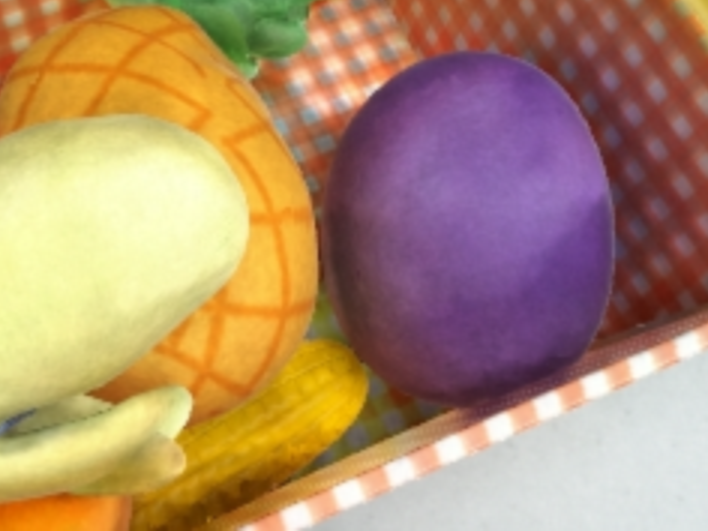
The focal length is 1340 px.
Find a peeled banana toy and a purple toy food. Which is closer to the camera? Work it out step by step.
Peeled banana toy: pixel (46, 244), depth ≈ 22.8 cm
Purple toy food: pixel (475, 292), depth ≈ 30.0 cm
Depths: 22.8 < 30.0
Closer: peeled banana toy
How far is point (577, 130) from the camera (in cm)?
32.0
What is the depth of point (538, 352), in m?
0.305
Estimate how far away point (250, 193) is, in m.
0.290
